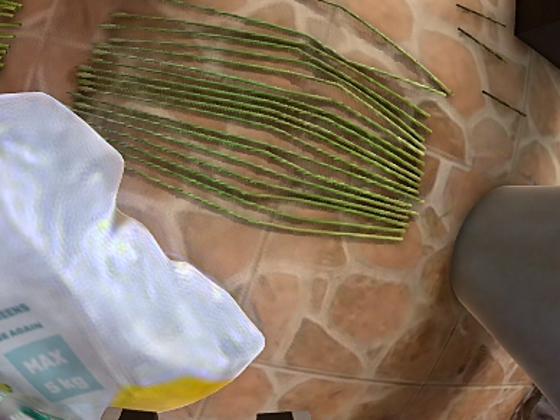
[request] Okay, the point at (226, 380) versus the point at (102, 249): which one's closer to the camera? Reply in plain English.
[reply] I'd say the point at (102, 249).
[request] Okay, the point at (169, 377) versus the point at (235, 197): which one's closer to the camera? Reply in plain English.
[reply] I'd say the point at (169, 377).
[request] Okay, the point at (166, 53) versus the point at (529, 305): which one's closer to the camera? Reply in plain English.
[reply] I'd say the point at (529, 305).
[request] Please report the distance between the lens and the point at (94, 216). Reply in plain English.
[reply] I'd say 26 centimeters.
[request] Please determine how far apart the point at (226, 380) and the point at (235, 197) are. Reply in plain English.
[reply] It's about 18 centimeters.
